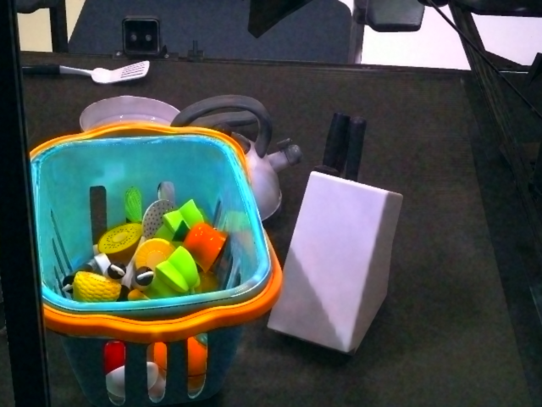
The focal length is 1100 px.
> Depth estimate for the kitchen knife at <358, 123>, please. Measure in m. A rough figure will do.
0.92
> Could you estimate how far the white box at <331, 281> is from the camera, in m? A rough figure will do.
0.91
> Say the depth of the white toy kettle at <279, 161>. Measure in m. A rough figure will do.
1.09
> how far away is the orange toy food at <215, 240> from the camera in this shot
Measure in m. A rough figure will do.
0.92
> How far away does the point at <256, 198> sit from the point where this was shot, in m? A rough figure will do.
1.07
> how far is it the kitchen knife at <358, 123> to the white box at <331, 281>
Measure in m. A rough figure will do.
0.13
